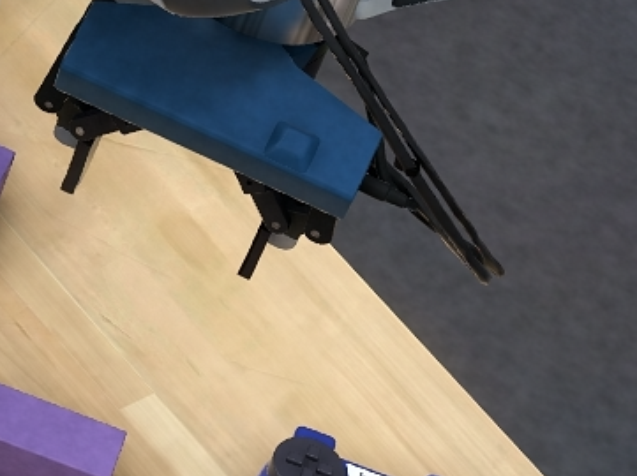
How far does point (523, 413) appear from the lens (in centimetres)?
320.0

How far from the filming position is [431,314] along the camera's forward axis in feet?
10.669

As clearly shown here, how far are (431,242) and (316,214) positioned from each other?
6.292 ft

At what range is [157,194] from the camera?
1.829 metres

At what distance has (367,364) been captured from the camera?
178.9 centimetres

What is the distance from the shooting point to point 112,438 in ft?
5.398

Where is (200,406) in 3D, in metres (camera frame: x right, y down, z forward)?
(-0.066, 0.093, 1.728)

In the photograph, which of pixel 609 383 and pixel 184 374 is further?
pixel 609 383

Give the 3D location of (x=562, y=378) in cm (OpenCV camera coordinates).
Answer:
(25.4, 14.6, 325.0)

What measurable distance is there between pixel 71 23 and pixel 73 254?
0.190 m

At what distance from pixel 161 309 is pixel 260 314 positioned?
60mm

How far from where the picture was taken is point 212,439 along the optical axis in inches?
67.51

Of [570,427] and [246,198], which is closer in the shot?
[246,198]

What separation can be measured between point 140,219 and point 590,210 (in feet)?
5.480

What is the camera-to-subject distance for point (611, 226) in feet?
11.238

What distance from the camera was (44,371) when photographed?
1711 millimetres

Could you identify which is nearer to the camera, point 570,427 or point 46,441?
point 46,441
